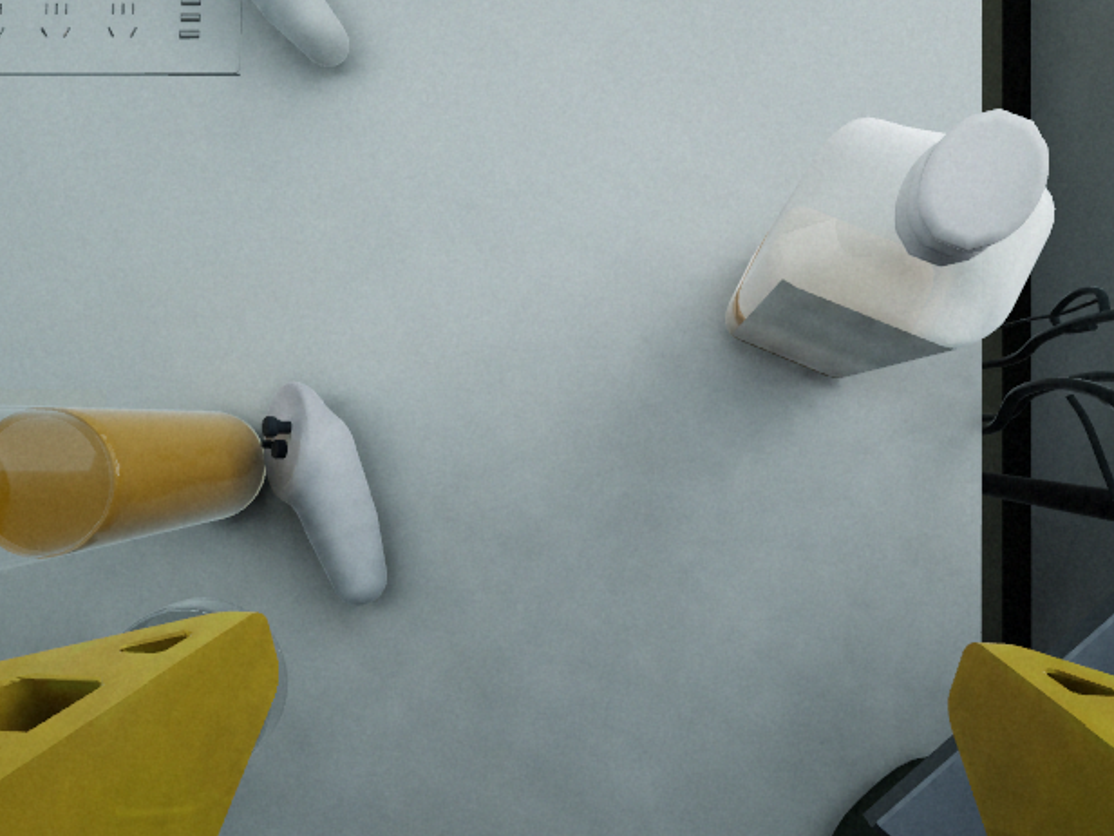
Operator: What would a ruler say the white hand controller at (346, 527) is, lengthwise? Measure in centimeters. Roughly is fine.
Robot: I make the white hand controller at (346, 527) about 13 centimeters.
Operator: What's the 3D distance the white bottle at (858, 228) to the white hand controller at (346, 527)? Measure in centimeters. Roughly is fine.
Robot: Somewhere around 30 centimeters.
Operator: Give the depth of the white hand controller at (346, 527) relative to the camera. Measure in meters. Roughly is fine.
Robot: The camera is 0.37 meters from the white hand controller at (346, 527).
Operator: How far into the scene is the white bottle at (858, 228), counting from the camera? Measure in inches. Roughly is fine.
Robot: Maybe 8 inches.
